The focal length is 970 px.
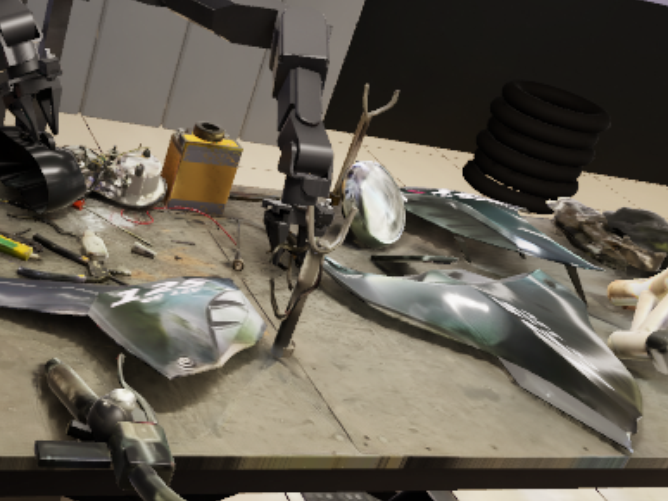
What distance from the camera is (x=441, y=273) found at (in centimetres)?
167.6

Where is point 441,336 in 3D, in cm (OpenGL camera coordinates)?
(16.3, -13.7, -161.9)

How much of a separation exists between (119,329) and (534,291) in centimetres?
76.9

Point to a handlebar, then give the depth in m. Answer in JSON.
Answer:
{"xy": [145, 446], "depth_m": 0.978}

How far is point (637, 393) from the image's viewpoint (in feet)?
5.15

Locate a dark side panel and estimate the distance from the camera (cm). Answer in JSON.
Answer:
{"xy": [513, 320], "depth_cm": 159.1}

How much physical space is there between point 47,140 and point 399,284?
610 millimetres

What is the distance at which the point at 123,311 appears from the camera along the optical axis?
1.25 metres

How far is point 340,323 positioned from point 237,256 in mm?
206

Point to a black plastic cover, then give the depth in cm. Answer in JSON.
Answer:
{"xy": [30, 170], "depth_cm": 161.5}

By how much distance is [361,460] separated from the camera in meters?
1.25

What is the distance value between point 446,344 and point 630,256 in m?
0.68

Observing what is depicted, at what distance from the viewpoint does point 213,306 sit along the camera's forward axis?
4.437ft

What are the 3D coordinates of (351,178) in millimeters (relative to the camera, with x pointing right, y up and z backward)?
(25, 130, -1802)

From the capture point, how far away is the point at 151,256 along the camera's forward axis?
1510 millimetres

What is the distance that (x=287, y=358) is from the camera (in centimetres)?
139.1

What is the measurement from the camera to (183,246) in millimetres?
1597
